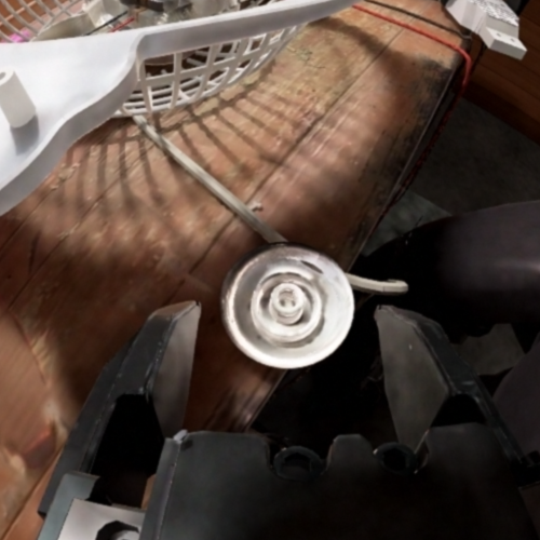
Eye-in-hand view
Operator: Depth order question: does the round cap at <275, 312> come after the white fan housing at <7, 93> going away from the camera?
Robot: Yes
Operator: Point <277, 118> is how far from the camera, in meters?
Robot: 0.174 m
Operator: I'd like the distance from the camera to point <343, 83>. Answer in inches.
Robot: 7.5 in
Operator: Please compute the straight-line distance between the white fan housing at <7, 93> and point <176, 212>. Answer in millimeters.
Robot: 91 mm
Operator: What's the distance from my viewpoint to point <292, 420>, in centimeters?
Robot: 72.7 cm
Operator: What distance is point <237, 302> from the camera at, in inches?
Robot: 4.9 in
